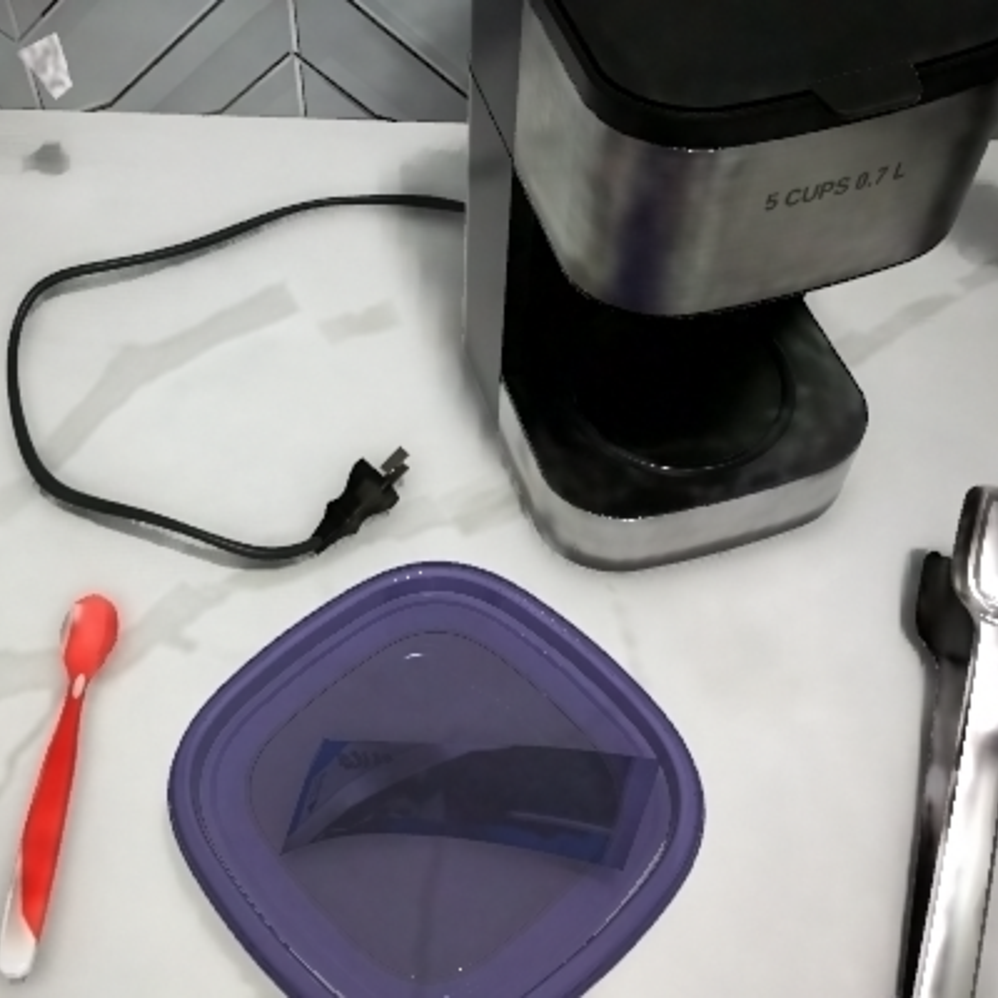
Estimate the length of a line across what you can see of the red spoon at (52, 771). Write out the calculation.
Real size ≈ 16.2 cm
Edges: (2, 973), (98, 594)
Size in the image = √((98 − 2)² + (973 − 594)²) = 391 px
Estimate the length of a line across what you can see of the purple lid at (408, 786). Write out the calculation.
Real size ≈ 17.0 cm
Edges: (267, 645), (601, 979)
Size in the image = √((601 − 267)² + (979 − 645)²) = 472 px
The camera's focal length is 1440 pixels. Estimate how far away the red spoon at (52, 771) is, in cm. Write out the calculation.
Distance = focal length × real size ÷ size in the image = 1440 × 16.2 ÷ 391 = 59.7 cm
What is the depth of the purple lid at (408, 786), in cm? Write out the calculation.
Distance = focal length × real size ÷ size in the image = 1440 × 17.0 ÷ 472 = 51.9 cm
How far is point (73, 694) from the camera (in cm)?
59.9
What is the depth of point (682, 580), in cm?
61.6
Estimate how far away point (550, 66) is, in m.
0.45
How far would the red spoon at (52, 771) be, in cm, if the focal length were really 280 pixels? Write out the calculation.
Distance = focal length × real size ÷ size in the image = 280 × 16.2 ÷ 391 = 11.6 cm
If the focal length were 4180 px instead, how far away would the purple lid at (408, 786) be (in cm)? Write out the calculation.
Distance = focal length × real size ÷ size in the image = 4180 × 17.0 ÷ 472 = 150.6 cm
